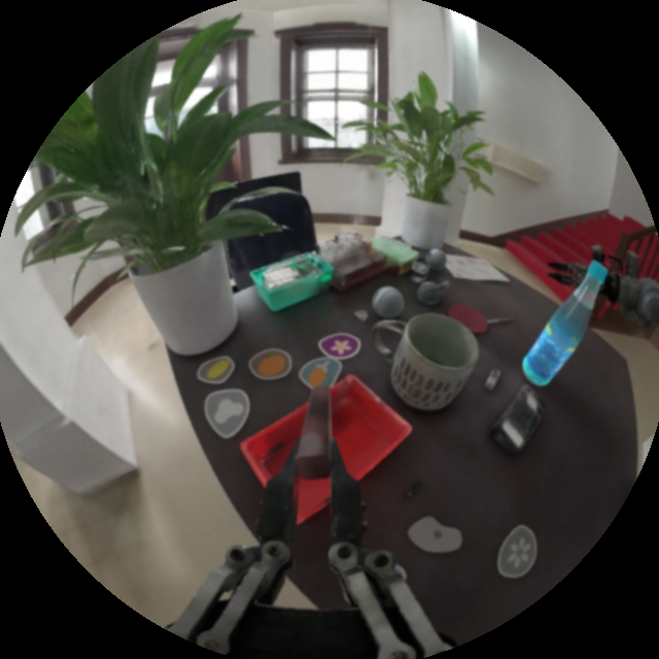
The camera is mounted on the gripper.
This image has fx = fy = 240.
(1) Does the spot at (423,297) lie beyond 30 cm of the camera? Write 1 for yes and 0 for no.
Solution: 1
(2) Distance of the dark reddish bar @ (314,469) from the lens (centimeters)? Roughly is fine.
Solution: 10 cm
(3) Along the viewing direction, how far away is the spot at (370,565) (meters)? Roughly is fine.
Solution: 0.05 m
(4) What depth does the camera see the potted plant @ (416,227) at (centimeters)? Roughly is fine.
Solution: 65 cm
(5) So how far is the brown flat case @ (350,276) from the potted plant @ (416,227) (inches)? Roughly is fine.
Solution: 14 in
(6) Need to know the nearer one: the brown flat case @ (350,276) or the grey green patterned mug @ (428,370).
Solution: The grey green patterned mug
